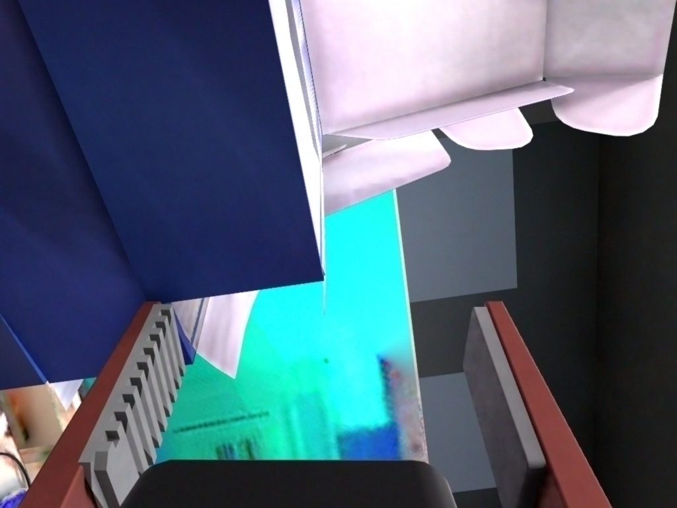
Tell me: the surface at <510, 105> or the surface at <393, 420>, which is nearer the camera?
the surface at <510, 105>
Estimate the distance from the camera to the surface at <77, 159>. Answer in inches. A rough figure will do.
4 inches
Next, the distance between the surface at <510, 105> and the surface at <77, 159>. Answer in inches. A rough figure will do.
6 inches
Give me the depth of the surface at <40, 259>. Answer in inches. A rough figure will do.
5 inches
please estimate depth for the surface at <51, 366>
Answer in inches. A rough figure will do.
6 inches
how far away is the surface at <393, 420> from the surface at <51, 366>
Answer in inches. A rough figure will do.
14 inches
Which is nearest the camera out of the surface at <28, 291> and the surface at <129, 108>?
the surface at <129, 108>
